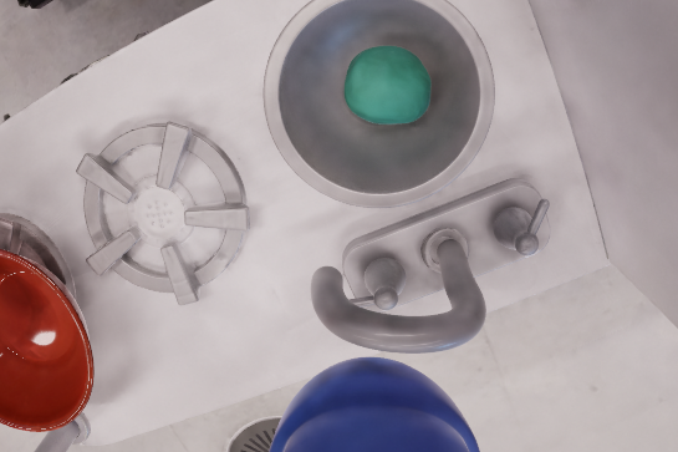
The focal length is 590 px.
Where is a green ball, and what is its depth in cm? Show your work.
Pixel: (377, 80)
Endpoints: (343, 85), (431, 85)
Size in the image = 431 - 343 = 88 px
Physical size ≈ 6.5 cm
Distance = focal length · physical size / size in the image = 590 · 6.5 / 88 = 43.6 cm
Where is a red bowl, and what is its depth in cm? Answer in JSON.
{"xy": [39, 386], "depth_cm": 43.6}
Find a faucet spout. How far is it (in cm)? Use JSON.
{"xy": [385, 330], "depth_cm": 28.6}
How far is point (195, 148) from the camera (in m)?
0.400
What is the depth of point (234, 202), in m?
0.415
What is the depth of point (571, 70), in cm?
35.8
